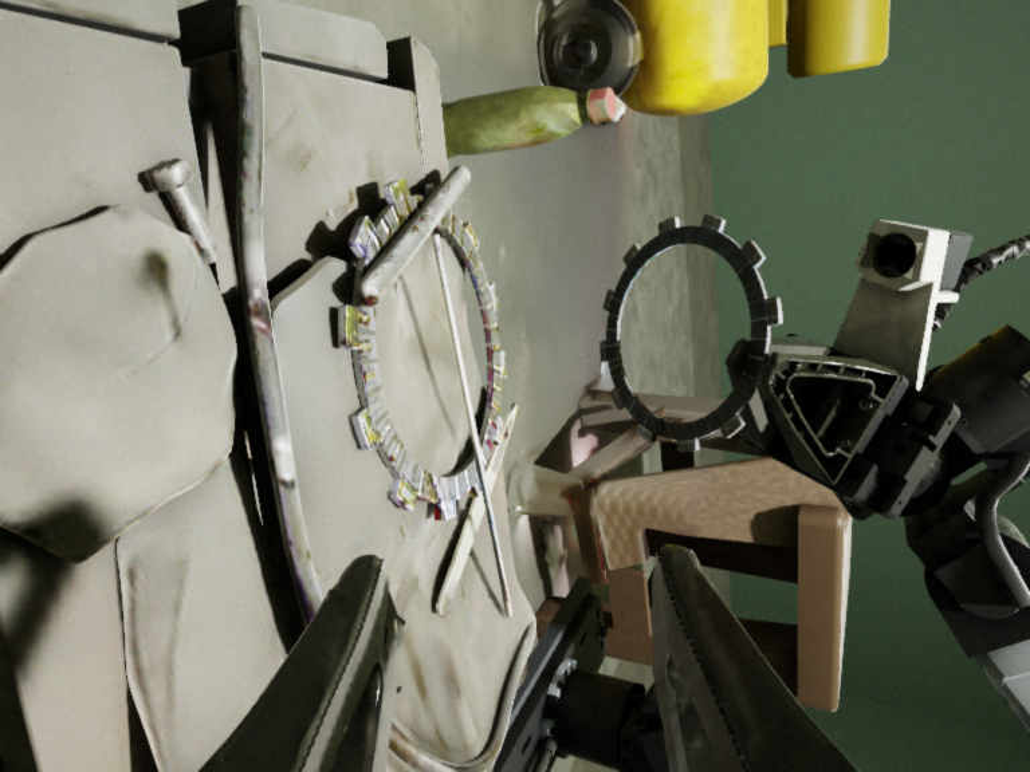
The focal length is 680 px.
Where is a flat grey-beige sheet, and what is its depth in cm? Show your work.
Pixel: (71, 422)
Endpoints: (118, 203), (118, 535)
Size in pixels = 535 - 203 = 332 px
Real size ≈ 7.4 cm
Distance from the camera = focal length × real size / size in pixels = 680 × 7.4 / 332 = 15.2 cm
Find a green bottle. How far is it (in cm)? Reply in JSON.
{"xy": [551, 121], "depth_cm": 67.1}
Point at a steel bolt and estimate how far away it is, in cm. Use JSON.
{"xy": [180, 197], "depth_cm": 16.5}
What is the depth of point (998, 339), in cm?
38.1
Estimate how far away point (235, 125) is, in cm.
18.5
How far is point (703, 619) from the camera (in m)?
0.083
